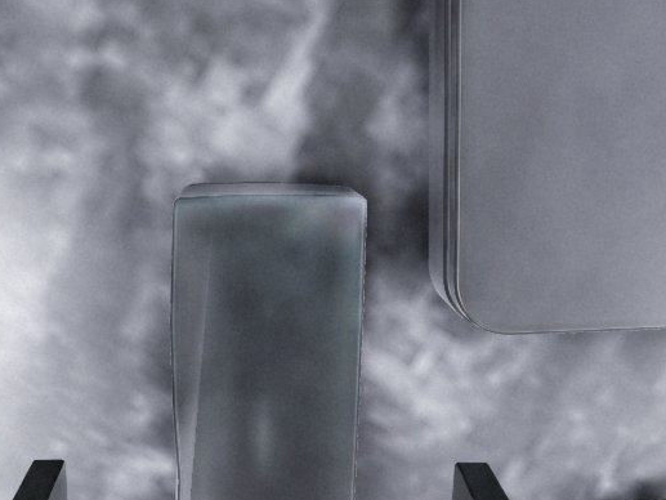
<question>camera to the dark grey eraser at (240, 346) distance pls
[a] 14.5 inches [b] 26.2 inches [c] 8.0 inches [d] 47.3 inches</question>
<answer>c</answer>
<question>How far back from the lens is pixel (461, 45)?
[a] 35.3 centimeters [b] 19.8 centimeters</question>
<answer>b</answer>
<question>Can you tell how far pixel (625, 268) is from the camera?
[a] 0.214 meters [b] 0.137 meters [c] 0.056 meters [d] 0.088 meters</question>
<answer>a</answer>
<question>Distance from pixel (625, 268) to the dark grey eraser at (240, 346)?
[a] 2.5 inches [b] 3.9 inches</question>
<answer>b</answer>
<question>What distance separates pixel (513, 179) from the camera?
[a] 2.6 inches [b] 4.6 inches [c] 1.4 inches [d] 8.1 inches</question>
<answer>d</answer>
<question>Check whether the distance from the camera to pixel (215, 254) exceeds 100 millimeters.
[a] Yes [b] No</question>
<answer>a</answer>
